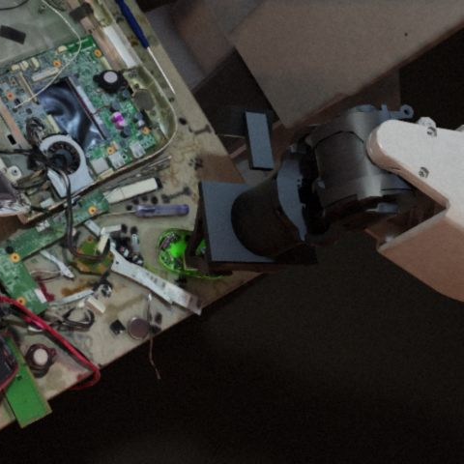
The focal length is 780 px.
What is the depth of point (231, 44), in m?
1.35
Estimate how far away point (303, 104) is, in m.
1.07
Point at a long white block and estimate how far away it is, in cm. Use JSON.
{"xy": [144, 185], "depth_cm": 72.4}
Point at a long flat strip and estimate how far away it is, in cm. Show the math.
Location: (151, 284)
Edges: (137, 273), (172, 301)
Apparent span = √((172 − 137)² + (301 − 273)²) = 45 px
Physical span ≈ 4.0 cm
Depth = focal length × physical span ÷ apparent span = 780 × 4.0 ÷ 45 = 69.3 cm
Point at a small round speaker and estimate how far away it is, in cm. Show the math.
Location: (35, 361)
Edges: (30, 369), (45, 346)
Apparent span = √((45 − 30)² + (369 − 346)²) = 27 px
Physical span ≈ 2.2 cm
Depth = focal length × physical span ÷ apparent span = 780 × 2.2 ÷ 27 = 63.6 cm
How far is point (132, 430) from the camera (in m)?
1.44
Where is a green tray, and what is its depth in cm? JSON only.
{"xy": [173, 248], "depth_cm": 72.4}
